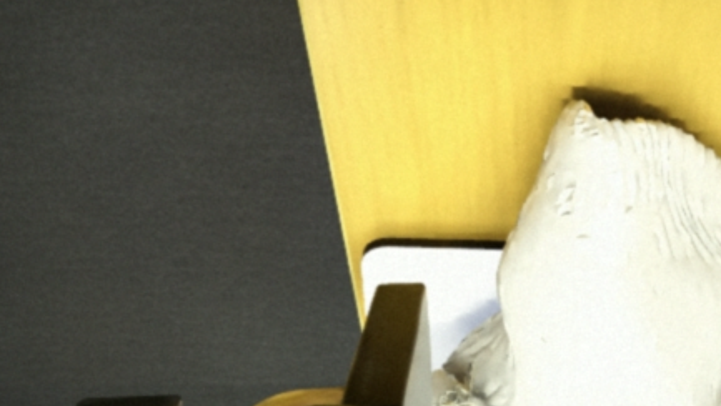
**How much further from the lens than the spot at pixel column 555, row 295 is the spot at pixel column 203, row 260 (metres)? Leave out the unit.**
1.25

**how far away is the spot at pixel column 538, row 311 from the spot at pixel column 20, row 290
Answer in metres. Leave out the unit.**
1.43

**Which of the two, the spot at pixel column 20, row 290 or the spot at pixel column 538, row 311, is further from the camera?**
spot at pixel column 20, row 290

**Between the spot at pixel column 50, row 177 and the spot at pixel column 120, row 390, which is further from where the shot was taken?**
spot at pixel column 120, row 390

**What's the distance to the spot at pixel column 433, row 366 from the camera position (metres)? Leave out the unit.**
0.41

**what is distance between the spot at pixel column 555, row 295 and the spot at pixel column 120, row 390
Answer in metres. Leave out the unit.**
1.59

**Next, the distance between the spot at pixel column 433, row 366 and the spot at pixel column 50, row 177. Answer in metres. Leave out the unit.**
1.14

